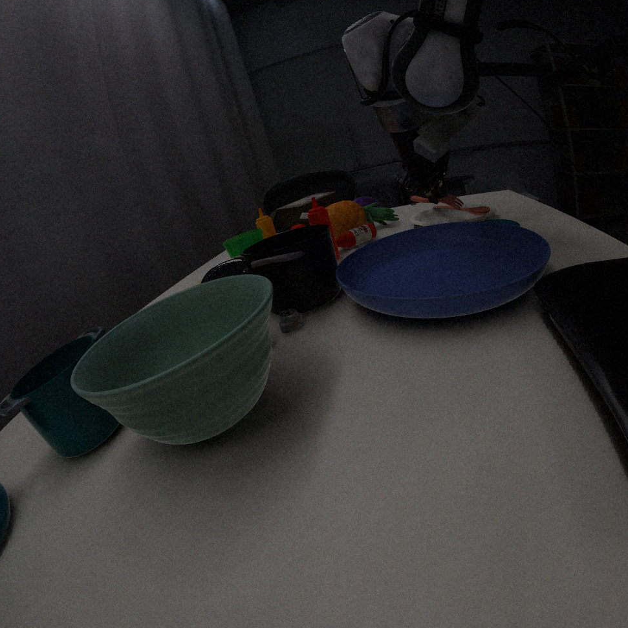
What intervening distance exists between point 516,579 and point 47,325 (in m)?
0.92

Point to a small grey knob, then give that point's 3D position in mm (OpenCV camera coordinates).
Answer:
(290, 323), at (-26, 10, 345)

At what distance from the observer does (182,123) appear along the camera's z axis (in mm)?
1259

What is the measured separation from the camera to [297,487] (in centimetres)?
16.7

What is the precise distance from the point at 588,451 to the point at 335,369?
0.650ft

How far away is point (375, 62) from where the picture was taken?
32.7cm

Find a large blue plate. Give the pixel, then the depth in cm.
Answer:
[476, 255], 37.0 cm

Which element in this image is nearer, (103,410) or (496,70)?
(103,410)

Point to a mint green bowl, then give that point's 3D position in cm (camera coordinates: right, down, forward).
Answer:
(205, 345), at (-10.4, 3.0, 29.6)

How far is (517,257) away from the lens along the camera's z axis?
0.33 metres

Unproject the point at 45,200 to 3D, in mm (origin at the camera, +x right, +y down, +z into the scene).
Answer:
(-707, -296, 604)

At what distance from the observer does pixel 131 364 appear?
25.4cm

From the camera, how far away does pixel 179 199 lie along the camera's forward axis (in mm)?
1210

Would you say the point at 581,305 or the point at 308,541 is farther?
the point at 581,305

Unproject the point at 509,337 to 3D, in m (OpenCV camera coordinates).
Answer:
(0.158, 0.019, 0.227)

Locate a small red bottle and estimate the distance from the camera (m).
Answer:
(346, 237), 0.578 m

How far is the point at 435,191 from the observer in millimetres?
548

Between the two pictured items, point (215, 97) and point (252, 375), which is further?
point (215, 97)

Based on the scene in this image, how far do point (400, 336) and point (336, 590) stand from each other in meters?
0.21

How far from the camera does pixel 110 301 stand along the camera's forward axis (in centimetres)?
79.2

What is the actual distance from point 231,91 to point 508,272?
2.25m
